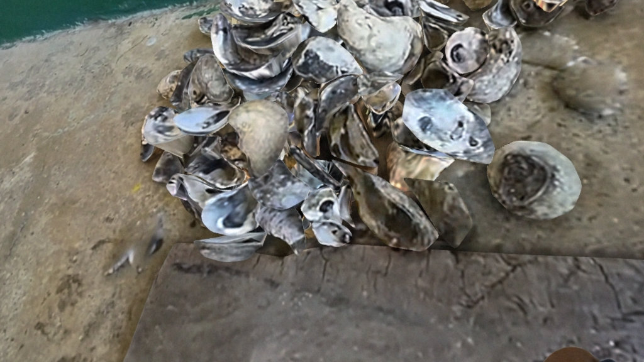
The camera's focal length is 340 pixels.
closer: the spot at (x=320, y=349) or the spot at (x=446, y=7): The spot at (x=320, y=349).
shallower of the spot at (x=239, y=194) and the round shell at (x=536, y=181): The round shell at (x=536, y=181).
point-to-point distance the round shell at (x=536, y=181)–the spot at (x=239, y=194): 20.0 centimetres.
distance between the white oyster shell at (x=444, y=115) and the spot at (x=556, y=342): 14.2 centimetres.
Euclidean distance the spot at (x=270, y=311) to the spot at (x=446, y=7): 28.8 centimetres.
